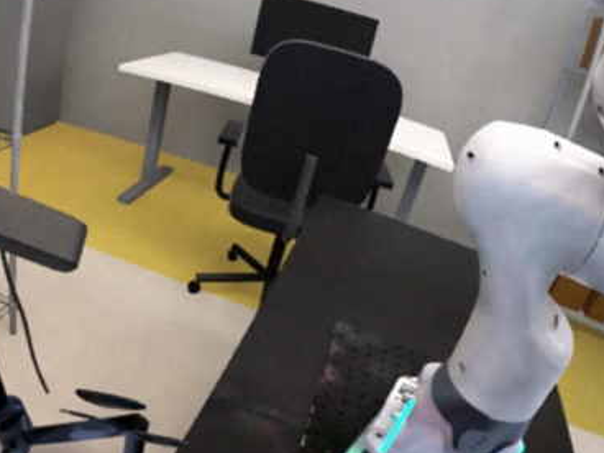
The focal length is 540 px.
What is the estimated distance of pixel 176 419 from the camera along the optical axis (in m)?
1.555

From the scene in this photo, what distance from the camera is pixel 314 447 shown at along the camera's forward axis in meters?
0.619

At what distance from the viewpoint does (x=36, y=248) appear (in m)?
0.313

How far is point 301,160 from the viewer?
5.822ft

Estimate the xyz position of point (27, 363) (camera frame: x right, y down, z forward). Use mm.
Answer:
(-884, 446, 1539)

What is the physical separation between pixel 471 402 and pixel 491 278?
0.408 ft

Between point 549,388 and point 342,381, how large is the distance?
1.111ft

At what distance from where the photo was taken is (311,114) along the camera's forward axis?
5.519 feet

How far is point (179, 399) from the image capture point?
1.635 m

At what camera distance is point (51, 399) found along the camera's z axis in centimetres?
144.8

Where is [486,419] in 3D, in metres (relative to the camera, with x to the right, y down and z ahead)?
(0.184, 0.179, 0.478)

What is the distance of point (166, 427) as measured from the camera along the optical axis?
1.512 metres

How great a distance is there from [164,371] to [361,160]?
38.10 inches

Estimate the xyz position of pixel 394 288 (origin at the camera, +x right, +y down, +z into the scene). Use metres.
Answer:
(0.188, 0.121, 1.069)

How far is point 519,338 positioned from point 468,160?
0.160m

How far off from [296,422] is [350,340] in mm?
209

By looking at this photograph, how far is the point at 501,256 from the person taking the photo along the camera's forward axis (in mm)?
437
